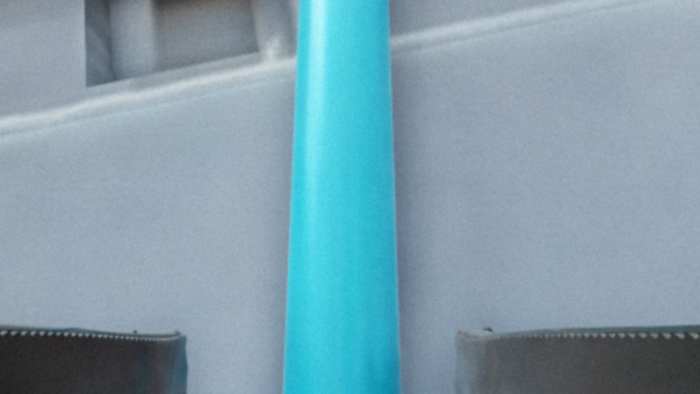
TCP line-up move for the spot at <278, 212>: 1.0 centimetres left, 1.7 centimetres up
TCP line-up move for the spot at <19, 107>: 7.7 centimetres left, 3.8 centimetres up
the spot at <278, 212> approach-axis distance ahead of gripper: 4.3 centimetres
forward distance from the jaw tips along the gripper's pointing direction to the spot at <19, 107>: 7.6 centimetres
